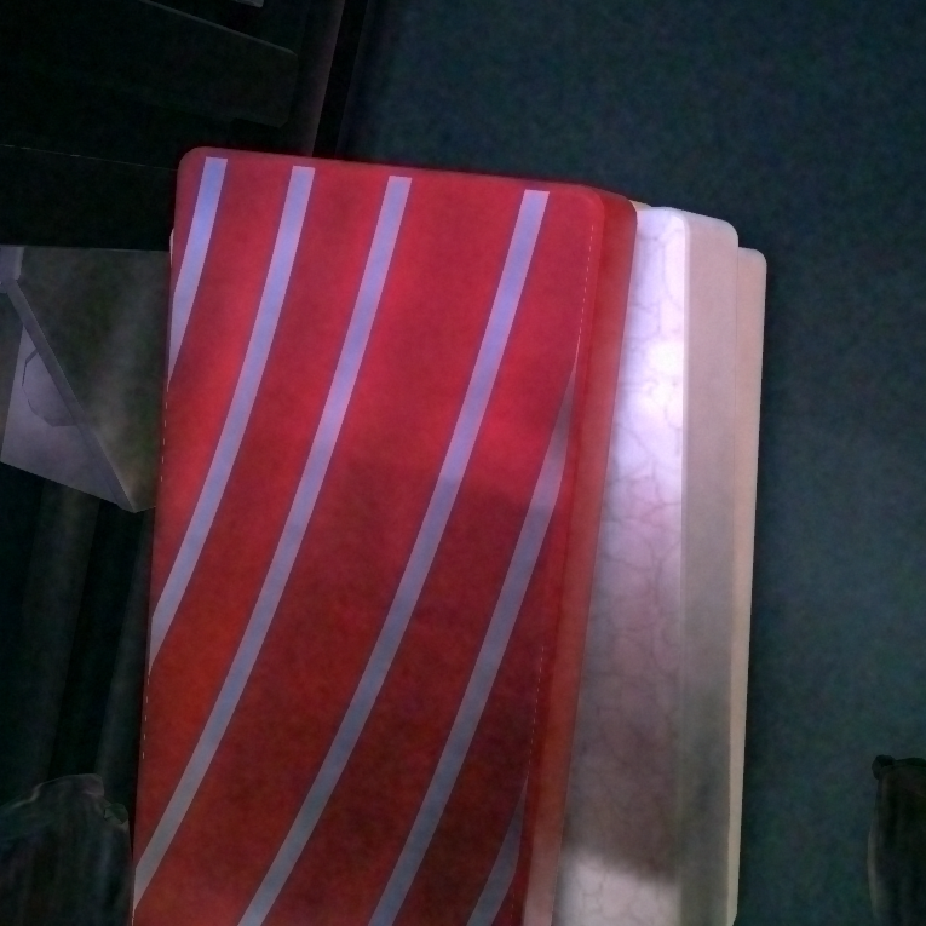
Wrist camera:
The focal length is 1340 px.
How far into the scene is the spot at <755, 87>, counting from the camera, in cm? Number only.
13.2
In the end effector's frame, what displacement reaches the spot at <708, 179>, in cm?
2.1 right / 3.8 up / 5.3 forward
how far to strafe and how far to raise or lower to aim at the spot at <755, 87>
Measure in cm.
2.5 right / 4.7 up
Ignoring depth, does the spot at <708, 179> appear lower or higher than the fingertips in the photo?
higher
